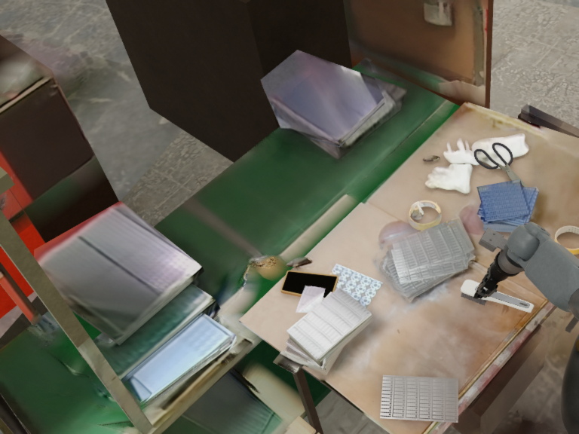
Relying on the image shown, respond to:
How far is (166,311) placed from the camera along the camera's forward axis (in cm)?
225.9

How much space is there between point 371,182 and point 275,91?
561 mm

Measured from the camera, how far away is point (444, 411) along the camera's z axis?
1.926 metres

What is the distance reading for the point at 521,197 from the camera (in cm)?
222.4

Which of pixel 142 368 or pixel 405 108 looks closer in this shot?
pixel 142 368

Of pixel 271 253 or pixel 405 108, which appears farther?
pixel 405 108

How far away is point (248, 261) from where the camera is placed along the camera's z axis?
7.901 feet

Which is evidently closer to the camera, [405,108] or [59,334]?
[59,334]

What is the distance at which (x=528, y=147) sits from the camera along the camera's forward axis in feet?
7.955

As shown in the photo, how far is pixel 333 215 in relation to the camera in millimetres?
2468

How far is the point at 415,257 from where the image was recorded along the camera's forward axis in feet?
7.220

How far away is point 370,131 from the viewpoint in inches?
104.89

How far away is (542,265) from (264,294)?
0.905 m

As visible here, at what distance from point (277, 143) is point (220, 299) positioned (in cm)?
66.1

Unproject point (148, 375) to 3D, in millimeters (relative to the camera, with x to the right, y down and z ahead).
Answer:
(-391, 439, 2143)

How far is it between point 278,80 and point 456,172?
32.31 inches

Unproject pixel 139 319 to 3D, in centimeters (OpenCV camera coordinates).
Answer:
(-43.3, 29.6, 222.6)
